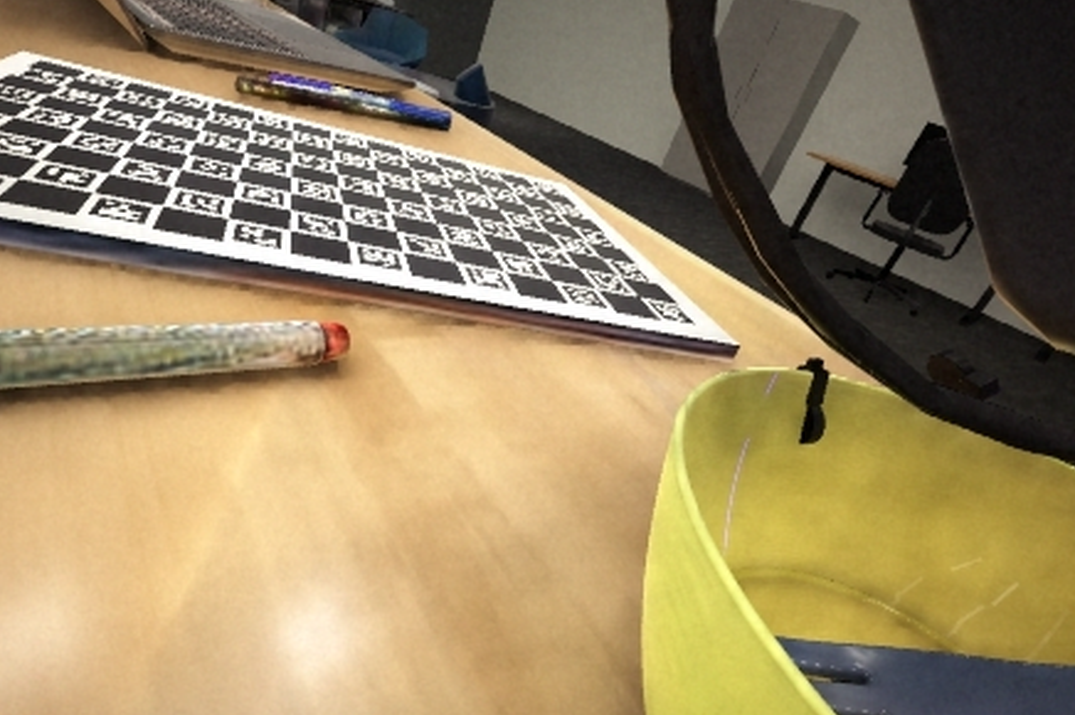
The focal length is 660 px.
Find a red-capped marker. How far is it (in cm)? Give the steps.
Position in the image: (144, 353)
Edges: (76, 328), (80, 381)
Apparent size = sqrt((80 - 76)**2 + (381 - 328)**2) = 53 px
Real size ~ 1.1 cm
Distance = focal length * real size / apparent size = 660 * 1.1 / 53 = 13.7 cm
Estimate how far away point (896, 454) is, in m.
0.142
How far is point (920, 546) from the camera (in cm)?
14.1
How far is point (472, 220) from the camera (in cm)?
29.4
